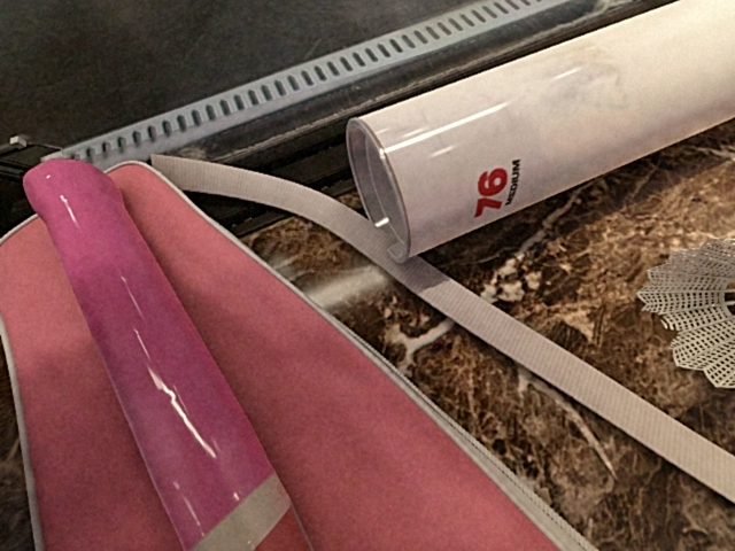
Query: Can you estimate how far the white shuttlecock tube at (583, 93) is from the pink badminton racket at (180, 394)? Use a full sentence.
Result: The 3D distance between the pink badminton racket at (180, 394) and the white shuttlecock tube at (583, 93) comes to 171 millimetres.
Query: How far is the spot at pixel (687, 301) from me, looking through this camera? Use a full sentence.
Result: From the viewpoint of this photo, the spot at pixel (687, 301) is 126 millimetres away.
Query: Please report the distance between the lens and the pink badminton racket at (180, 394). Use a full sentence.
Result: The distance between the camera and the pink badminton racket at (180, 394) comes out to 74 millimetres.
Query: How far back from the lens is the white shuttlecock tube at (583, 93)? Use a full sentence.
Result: The z-distance from the camera to the white shuttlecock tube at (583, 93) is 95 millimetres.
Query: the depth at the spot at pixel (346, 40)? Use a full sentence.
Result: Looking through the camera, the spot at pixel (346, 40) is about 211 millimetres away.
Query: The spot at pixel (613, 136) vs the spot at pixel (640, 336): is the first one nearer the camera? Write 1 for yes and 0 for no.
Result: 1
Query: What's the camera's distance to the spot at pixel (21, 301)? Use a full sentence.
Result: By my estimate, the spot at pixel (21, 301) is 115 millimetres from the camera.
